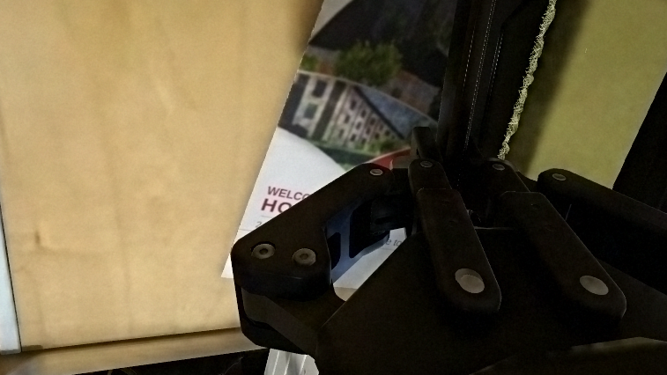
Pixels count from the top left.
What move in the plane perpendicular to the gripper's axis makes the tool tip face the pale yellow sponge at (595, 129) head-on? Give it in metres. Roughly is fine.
right by 0.08, then up by 0.01
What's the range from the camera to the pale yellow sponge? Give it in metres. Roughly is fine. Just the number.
0.17
